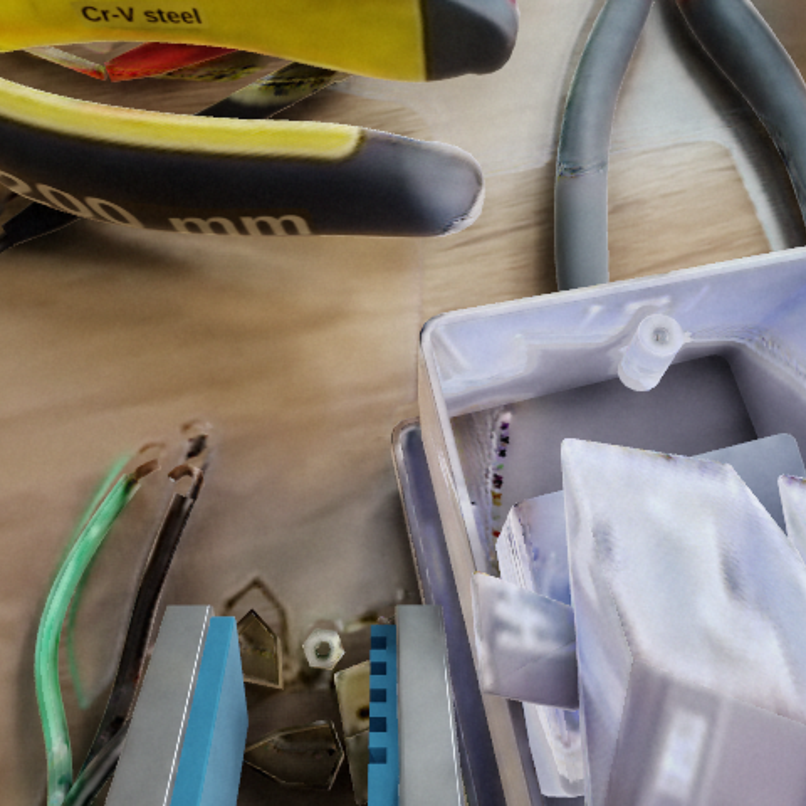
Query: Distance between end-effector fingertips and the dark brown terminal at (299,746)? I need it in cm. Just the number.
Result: 3
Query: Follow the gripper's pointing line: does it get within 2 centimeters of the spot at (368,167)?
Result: No.
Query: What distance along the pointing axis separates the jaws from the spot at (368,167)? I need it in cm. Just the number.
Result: 7
